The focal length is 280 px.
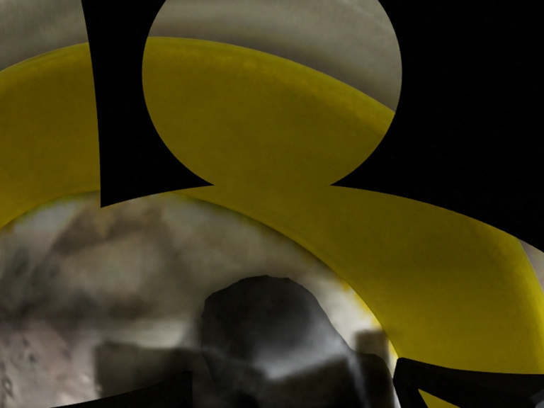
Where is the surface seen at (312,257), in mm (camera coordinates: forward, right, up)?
(130, 19, -25)

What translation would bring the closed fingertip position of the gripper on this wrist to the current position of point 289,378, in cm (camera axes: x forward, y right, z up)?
(-1.4, -0.5, 1.2)

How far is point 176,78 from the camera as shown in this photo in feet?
0.27

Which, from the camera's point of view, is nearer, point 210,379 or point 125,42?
point 125,42

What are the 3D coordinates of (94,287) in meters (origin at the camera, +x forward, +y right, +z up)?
(0.103, -0.078, -0.037)

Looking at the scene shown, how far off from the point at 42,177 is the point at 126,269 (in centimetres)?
6.0

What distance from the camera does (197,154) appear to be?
107 millimetres

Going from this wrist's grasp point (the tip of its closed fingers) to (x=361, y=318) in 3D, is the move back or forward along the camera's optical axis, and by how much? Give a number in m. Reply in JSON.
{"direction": "forward", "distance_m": 0.018}

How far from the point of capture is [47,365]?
0.08m

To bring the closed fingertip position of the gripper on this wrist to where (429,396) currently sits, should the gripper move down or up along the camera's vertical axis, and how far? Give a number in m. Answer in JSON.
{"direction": "down", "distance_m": 0.018}

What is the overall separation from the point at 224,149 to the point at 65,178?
0.08 m

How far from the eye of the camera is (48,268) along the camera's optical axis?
0.10 m

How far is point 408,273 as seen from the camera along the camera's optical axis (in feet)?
0.33

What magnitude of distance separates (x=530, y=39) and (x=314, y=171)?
0.284ft

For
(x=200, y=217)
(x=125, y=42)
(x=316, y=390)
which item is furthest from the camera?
(x=200, y=217)

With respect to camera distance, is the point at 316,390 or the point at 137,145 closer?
the point at 137,145

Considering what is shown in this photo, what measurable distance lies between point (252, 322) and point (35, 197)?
0.391ft

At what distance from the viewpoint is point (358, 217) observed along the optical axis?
103 millimetres

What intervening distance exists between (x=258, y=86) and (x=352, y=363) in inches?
4.75

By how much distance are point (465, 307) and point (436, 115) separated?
10.4 centimetres

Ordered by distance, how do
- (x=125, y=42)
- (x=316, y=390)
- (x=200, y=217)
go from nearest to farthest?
(x=125, y=42) < (x=316, y=390) < (x=200, y=217)

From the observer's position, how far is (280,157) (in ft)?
0.33

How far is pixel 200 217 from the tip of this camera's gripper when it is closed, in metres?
0.09

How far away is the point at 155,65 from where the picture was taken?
0.251ft

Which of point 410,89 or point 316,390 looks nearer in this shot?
point 410,89

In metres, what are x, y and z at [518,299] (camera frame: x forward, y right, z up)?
(0.066, 0.084, -0.033)

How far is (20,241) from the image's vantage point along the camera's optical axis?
0.325ft
